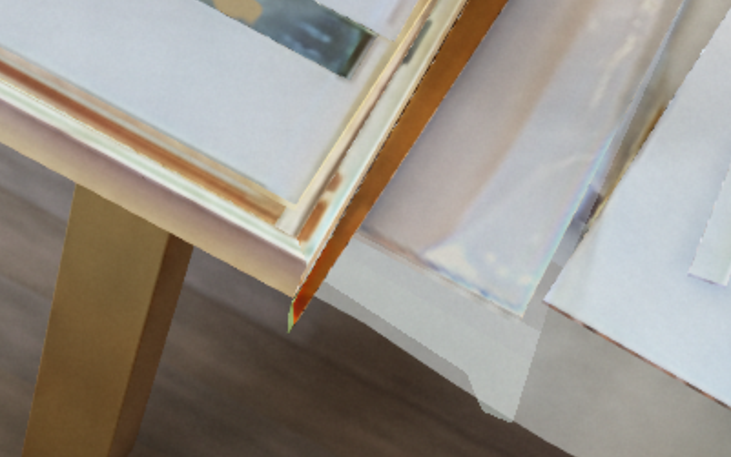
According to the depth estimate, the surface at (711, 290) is 690 millimetres from the camera.
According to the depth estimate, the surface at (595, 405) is 770 millimetres from the camera.
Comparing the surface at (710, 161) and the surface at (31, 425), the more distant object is the surface at (31, 425).
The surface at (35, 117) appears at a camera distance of 627 millimetres.
